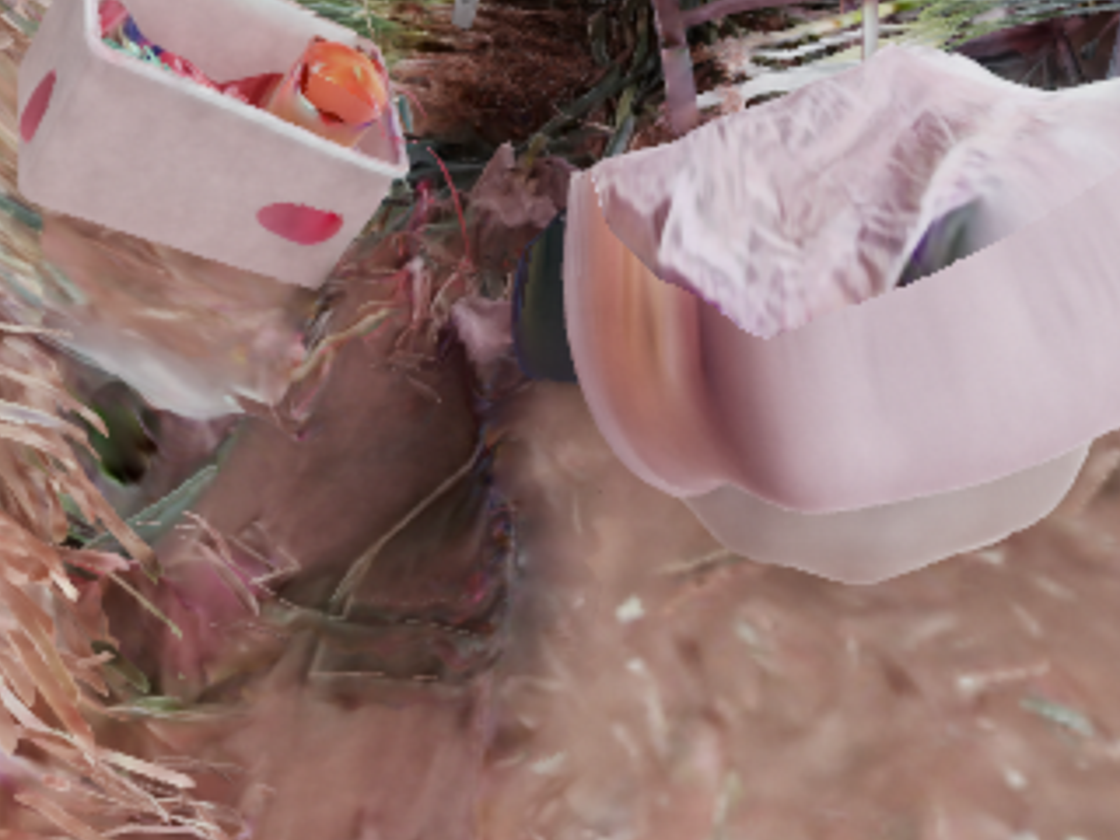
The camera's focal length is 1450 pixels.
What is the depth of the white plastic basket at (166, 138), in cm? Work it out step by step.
True size ≈ 58.0 cm
Edge pixels: (32, 44), (385, 192)
Apparent size = √((385 − 32)² + (192 − 44)²) = 383 px
Depth = focal length × true size ÷ apparent size = 1450 × 58.0 ÷ 383 = 219.6 cm
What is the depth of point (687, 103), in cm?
223.9
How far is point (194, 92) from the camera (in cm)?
203.7
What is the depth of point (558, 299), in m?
2.042
